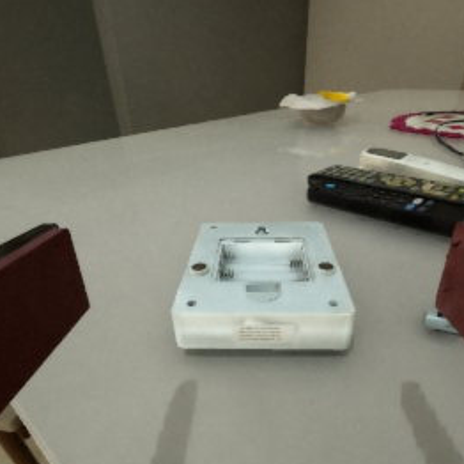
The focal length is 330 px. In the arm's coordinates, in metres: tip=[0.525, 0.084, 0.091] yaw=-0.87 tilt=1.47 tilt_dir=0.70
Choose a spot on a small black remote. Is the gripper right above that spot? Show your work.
Small black remote: at (378, 204)
Where the gripper would land: (258, 453)
Error right in the image: about 0.099 m
Error up in the image: about 0.200 m
Image right, in the arm's axes = (cos(yaw), sin(yaw)) = (cos(-0.87), sin(-0.87)) = (0.645, -0.764)
Image up, in the arm's axes = (-sin(yaw), cos(yaw)) = (0.764, 0.645)
Move = error right * image right + error up * image up = 0.099 * (0.645, -0.764) + 0.200 * (0.764, 0.645) = (0.217, 0.053) m
New position = tip + move = (0.525, 0.084) + (0.217, 0.053) = (0.742, 0.137) m
Length of the move = sqrt(0.217^2 + 0.053^2) = 0.223 m
Lined up (within 0.02 m)? 0.223 >= 0.02, so no
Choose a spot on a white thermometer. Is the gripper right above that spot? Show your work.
White thermometer: at (367, 160)
Where the gripper would land: (258, 453)
Error right in the image: about 0.118 m
Error up in the image: about 0.304 m
Image right, in the arm's axes = (cos(yaw), sin(yaw)) = (cos(-0.87), sin(-0.87)) = (0.645, -0.764)
Image up, in the arm's axes = (-sin(yaw), cos(yaw)) = (0.764, 0.645)
Move = error right * image right + error up * image up = 0.118 * (0.645, -0.764) + 0.304 * (0.764, 0.645) = (0.308, 0.106) m
New position = tip + move = (0.525, 0.084) + (0.308, 0.106) = (0.833, 0.190) m
Length of the move = sqrt(0.308^2 + 0.106^2) = 0.326 m
Lined up (within 0.02 m)? 0.326 >= 0.02, so no
